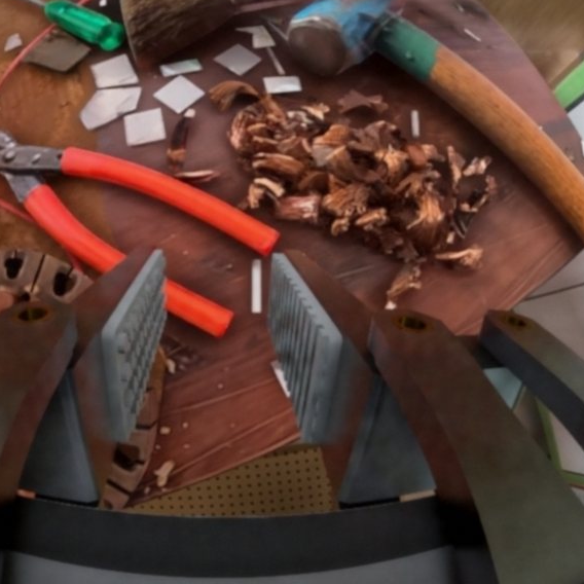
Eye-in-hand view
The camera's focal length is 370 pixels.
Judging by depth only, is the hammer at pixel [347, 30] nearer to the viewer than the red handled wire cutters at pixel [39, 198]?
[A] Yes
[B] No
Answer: [B]
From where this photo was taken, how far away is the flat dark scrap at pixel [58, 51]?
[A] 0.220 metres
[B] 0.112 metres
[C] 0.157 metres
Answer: [C]
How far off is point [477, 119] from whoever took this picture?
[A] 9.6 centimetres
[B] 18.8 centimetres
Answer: [B]
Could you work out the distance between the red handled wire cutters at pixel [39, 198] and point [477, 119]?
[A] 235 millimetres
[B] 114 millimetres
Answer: [A]
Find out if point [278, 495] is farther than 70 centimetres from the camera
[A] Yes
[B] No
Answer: [B]
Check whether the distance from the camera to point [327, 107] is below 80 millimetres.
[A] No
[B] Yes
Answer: [A]
